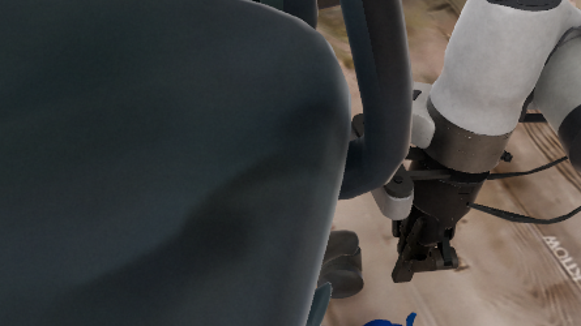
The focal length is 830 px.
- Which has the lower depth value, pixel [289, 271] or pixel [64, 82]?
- pixel [289, 271]
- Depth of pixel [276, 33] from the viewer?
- 667 mm
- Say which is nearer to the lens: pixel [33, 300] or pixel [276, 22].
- pixel [33, 300]
